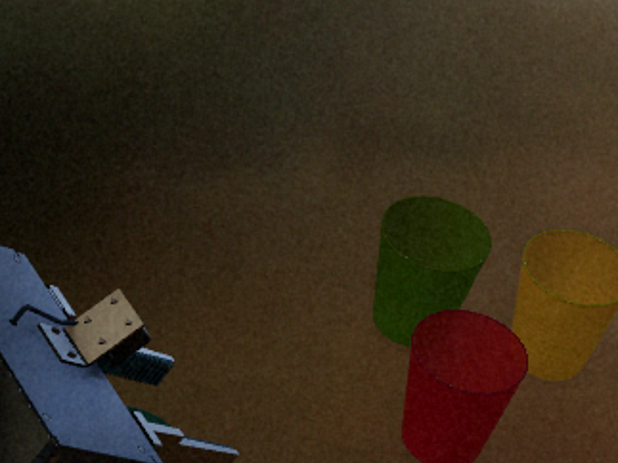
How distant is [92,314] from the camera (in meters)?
1.106

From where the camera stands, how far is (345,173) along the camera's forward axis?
1.627 meters

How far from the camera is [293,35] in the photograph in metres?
1.747

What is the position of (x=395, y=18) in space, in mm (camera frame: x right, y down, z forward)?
(69, -172, 1793)

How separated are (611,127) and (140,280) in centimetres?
43.9

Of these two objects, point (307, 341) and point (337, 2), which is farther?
point (337, 2)

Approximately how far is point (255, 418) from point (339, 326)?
0.369 feet

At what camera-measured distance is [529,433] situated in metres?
1.455

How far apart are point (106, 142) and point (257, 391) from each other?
0.260 metres

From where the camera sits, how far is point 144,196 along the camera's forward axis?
1563 millimetres

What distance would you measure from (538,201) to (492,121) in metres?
0.095

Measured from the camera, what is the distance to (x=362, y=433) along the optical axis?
1426mm

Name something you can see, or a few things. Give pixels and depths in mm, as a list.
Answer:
- green plastic cup (437, 247): 1510 mm
- yellow plastic cup (590, 291): 1508 mm
- red plastic cup (465, 381): 1435 mm

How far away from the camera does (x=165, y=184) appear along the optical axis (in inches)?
62.10

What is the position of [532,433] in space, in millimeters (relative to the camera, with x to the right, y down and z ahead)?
(147, 132, 1456)

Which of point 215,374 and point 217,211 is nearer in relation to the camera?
point 215,374

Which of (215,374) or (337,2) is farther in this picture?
(337,2)

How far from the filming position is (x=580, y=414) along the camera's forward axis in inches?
58.23
